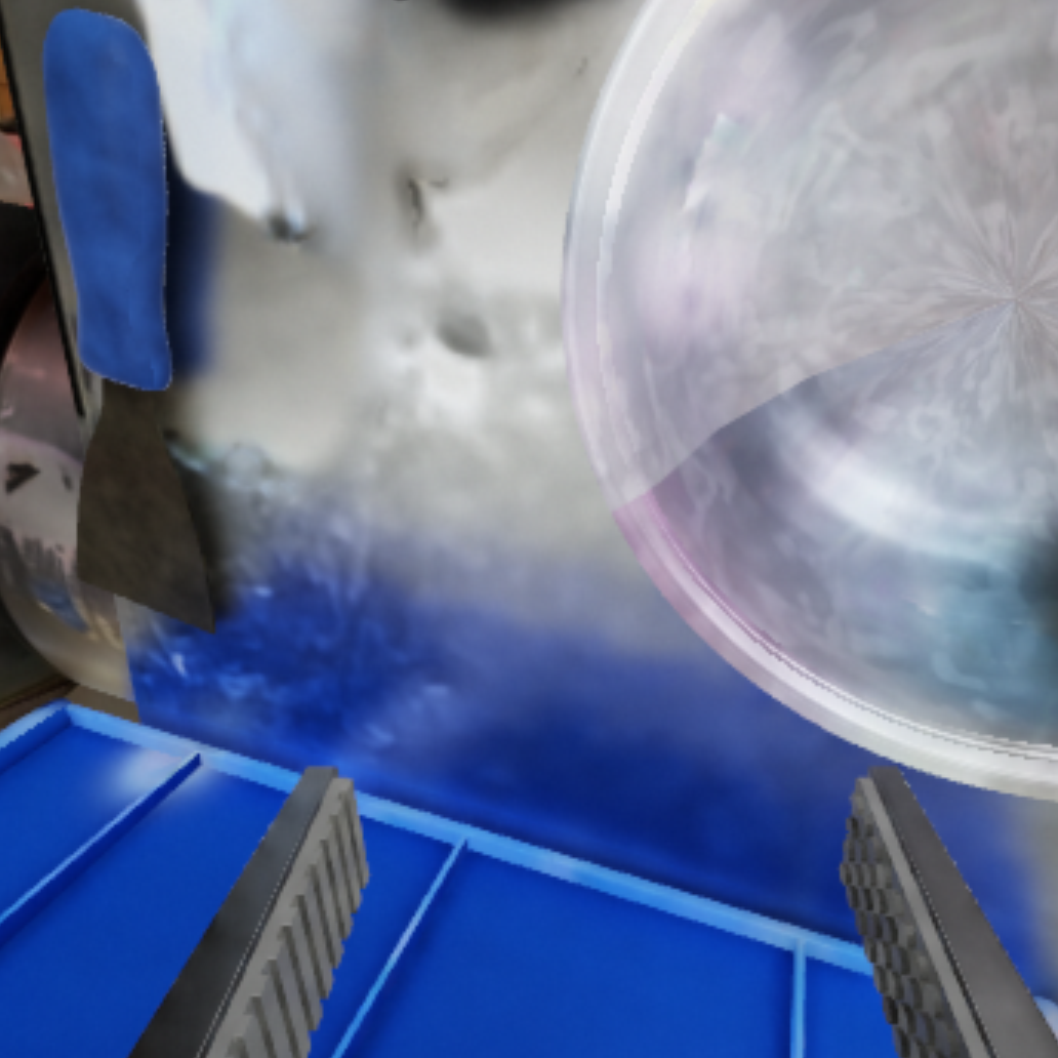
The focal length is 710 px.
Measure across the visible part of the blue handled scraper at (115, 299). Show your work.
Actual size ≈ 19.8 cm
Edge pixels: (85, 9), (147, 608)
Apparent size = √((147 - 85)² + (608 - 9)²) = 602 px
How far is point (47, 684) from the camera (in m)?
0.458
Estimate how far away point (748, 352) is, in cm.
16.8
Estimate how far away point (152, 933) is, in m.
0.227
